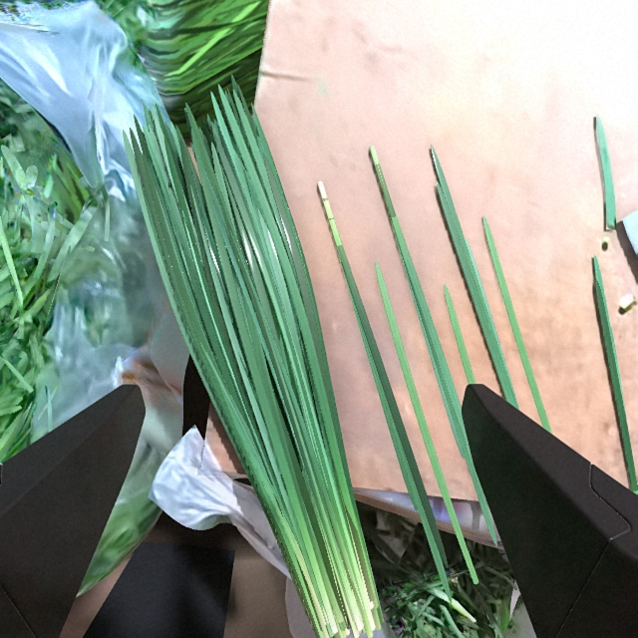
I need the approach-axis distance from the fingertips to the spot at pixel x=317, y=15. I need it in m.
The spot at pixel x=317, y=15: 0.287 metres.

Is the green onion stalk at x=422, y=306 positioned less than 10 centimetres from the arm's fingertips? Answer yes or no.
no

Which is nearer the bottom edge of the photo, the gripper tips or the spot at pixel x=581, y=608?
The spot at pixel x=581, y=608 is closer to the bottom edge than the gripper tips.

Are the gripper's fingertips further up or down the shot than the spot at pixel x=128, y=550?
In the shot, the gripper's fingertips appear further up.

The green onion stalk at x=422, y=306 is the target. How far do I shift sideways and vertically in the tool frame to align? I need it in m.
The in-plane displacement from the gripper axis to the green onion stalk at x=422, y=306 amounts to 0.078 metres right and 0.067 metres down.

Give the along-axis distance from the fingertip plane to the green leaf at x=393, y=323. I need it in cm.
17.1 centimetres from the fingertips.

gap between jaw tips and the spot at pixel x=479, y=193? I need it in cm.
roughly 26.3 centimetres

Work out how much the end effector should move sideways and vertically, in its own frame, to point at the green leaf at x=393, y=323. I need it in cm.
The gripper should go 5.7 centimetres right and 7.7 centimetres down.

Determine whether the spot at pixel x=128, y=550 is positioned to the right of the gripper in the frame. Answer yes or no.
no

